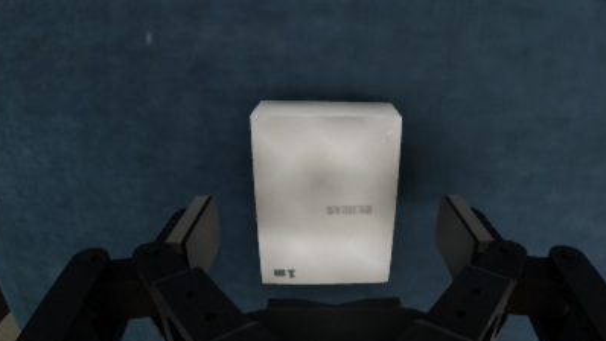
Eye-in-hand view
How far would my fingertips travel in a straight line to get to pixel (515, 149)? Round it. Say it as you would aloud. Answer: nine centimetres
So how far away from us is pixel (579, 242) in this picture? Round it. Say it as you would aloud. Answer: eighteen centimetres
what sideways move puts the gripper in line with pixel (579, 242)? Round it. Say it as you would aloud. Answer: right: fourteen centimetres
